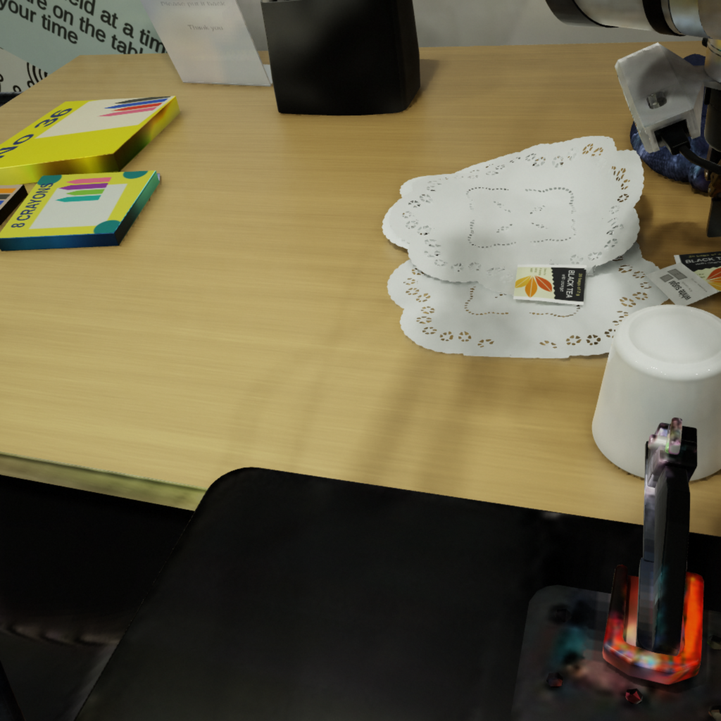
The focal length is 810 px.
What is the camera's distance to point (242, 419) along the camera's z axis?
64.4cm

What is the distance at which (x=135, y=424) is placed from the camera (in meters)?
0.66

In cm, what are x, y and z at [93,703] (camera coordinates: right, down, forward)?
(-9.9, 12.8, 30.0)

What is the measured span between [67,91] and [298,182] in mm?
593

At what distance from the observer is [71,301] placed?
2.675ft

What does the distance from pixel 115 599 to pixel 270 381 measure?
37.5cm

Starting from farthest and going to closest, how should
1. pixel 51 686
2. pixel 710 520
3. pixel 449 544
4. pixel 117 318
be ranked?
pixel 51 686 > pixel 117 318 > pixel 710 520 > pixel 449 544

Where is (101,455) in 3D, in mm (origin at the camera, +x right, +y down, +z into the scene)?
(-203, 75, 633)

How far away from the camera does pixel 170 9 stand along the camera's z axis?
1219 mm

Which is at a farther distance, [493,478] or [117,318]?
[117,318]

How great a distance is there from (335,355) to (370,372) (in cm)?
4.1

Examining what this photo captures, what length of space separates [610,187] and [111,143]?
640mm

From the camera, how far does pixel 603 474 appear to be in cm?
55.2

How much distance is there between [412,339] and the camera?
689mm

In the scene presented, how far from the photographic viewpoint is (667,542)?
280 mm

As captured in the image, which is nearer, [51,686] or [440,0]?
[51,686]

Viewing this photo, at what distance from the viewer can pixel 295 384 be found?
0.67 metres
